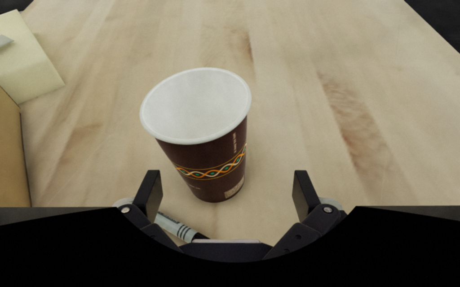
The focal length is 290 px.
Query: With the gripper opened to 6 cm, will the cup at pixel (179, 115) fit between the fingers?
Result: No
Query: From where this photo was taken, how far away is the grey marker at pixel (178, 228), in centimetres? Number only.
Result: 26.1
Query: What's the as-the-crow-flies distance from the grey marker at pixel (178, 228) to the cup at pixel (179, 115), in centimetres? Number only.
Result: 10.5
